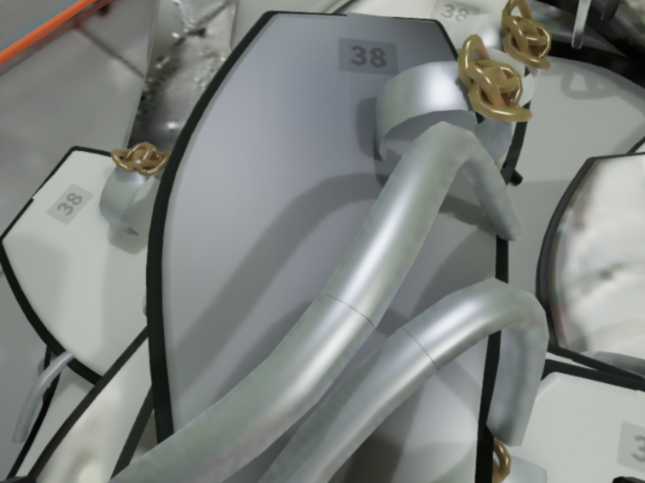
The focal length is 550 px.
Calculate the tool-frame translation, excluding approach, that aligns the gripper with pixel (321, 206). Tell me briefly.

Go 1 millimeter left and 49 millimeters up.

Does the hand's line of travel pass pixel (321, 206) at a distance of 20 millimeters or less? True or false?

false

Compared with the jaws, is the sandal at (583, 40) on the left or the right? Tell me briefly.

Right, that's it.

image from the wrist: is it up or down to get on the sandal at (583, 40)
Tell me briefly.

Up, as the camera sees it.

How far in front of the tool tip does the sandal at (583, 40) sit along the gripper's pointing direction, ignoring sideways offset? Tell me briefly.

Around 266 millimeters to go.

